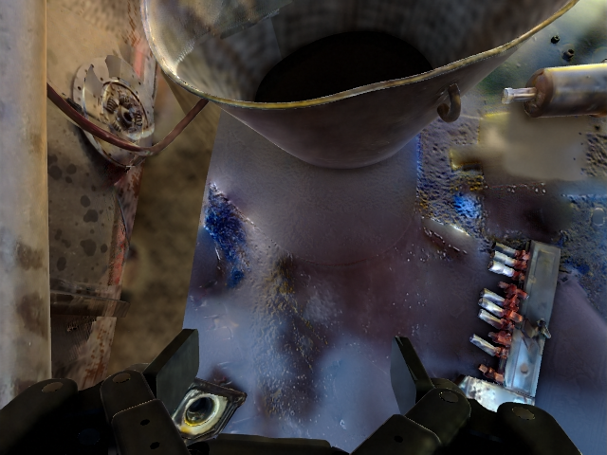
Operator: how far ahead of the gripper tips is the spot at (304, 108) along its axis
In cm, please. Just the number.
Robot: 14.2
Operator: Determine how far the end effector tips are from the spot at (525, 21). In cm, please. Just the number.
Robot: 44.1
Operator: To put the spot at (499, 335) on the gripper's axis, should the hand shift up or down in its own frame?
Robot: down
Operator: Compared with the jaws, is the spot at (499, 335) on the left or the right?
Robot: right
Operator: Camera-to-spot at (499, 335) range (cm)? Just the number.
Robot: 45.9
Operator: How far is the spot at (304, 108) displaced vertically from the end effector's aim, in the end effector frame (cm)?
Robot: up by 13.6
